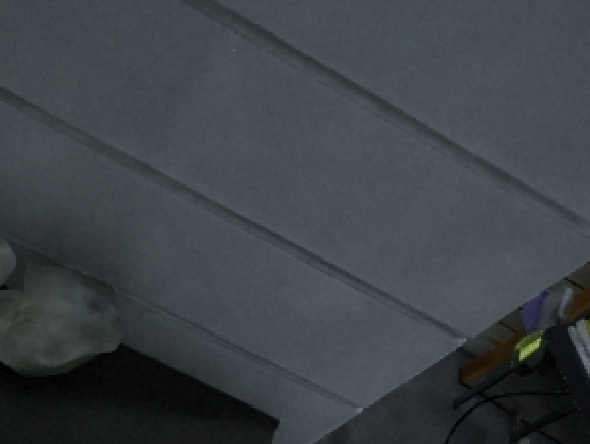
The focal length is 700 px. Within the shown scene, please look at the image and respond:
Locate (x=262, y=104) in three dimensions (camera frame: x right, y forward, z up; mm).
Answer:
(-12, 240, 40)

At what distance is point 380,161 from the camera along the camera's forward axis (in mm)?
251

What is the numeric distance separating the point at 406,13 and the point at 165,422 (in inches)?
8.51

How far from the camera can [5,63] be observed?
242 mm

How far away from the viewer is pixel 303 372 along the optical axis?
0.34 m

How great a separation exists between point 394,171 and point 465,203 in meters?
0.03

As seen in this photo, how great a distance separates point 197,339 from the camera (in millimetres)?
336

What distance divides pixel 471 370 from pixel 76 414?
1702 mm

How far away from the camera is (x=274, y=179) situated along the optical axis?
0.26m

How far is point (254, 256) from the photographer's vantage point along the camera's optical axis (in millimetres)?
292

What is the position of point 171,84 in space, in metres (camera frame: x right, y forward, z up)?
(-0.043, 0.239, 0.048)

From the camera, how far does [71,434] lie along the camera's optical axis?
0.30 m

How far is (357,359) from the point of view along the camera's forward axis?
0.33 m

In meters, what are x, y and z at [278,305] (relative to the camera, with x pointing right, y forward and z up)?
(-0.008, 0.310, -0.036)

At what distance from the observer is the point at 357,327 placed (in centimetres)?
31.3
